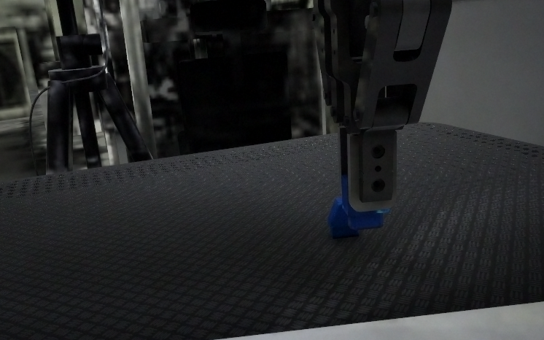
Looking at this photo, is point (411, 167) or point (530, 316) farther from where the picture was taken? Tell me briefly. Point (411, 167) is deeper.
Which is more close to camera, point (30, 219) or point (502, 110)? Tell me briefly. The nearer one is point (30, 219).
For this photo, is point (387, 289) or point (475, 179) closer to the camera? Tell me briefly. Pretty sure it's point (387, 289).
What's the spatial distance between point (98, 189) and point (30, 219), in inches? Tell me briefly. 3.2 inches
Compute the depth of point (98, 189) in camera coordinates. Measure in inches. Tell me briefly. Estimated at 19.8 inches.
